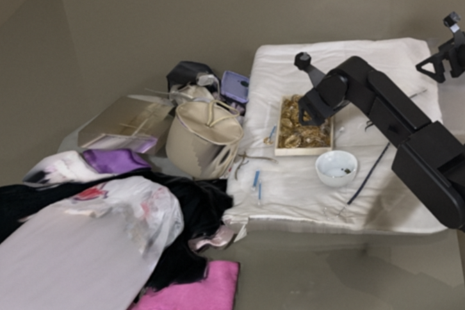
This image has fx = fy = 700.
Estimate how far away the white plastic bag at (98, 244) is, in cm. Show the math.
Real size ~ 29.9 cm
Opposite edges: (0, 244), (169, 244)
Size in the image = 169 - 0 = 169 px
Distance = focal length * real size / size in the image = 700 * 29.9 / 169 = 123.8 cm
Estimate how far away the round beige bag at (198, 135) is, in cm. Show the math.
Real size ~ 14.4 cm
Opposite edges: (171, 124), (236, 151)
Size in the image = sqrt((236 - 171)**2 + (151 - 124)**2) = 70 px
Distance = focal length * real size / size in the image = 700 * 14.4 / 70 = 144.0 cm
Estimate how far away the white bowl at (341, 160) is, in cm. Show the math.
Real size ~ 8.5 cm
Opposite edges: (316, 168), (356, 168)
Size in the image = 356 - 316 = 40 px
Distance = focal length * real size / size in the image = 700 * 8.5 / 40 = 148.8 cm
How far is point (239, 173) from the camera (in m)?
1.474
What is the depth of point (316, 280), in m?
1.257
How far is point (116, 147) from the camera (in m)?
1.413
